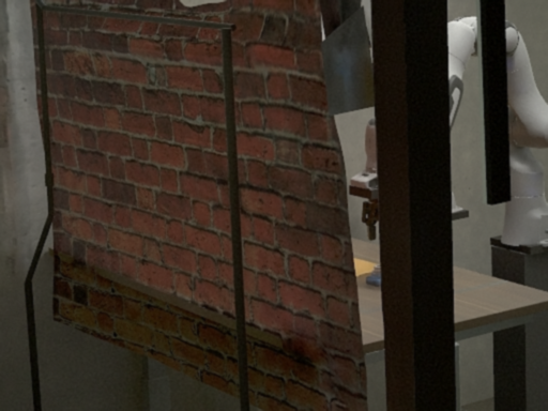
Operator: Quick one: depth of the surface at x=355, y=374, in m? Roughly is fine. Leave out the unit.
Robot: 3.7
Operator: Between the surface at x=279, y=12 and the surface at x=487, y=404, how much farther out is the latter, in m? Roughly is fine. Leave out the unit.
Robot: 2.4
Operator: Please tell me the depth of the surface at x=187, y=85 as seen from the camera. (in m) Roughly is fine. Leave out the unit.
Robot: 4.1
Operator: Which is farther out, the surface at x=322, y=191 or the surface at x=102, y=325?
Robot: surface at x=102, y=325
